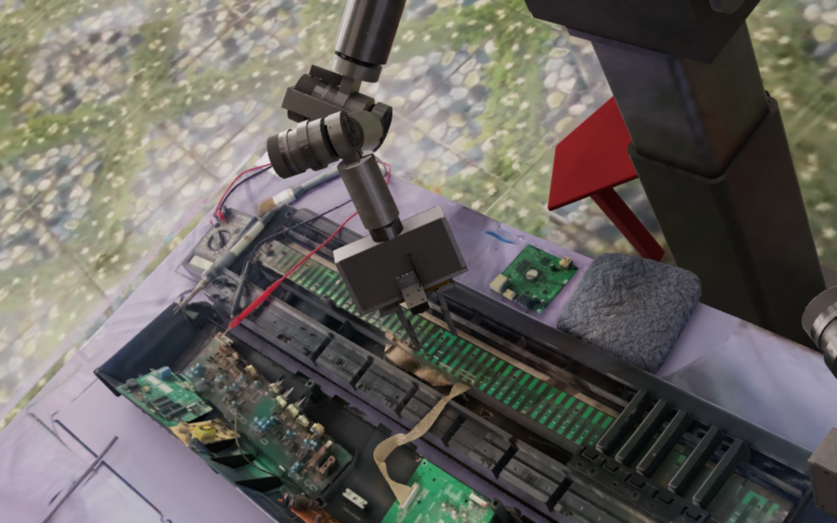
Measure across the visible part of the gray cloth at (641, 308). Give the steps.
True size ≈ 15.8 cm
Edges: (580, 279), (684, 329)
Apparent size = sqrt((684 - 580)^2 + (329 - 279)^2) = 115 px
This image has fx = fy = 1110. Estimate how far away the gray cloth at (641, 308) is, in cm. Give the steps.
Depth = focal length * true size / apparent size = 1110 * 15.8 / 115 = 152.5 cm
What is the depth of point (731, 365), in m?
1.39
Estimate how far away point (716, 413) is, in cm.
131.0
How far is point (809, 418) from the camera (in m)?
1.31
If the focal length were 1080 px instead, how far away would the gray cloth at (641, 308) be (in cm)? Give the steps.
Depth = focal length * true size / apparent size = 1080 * 15.8 / 115 = 148.4 cm
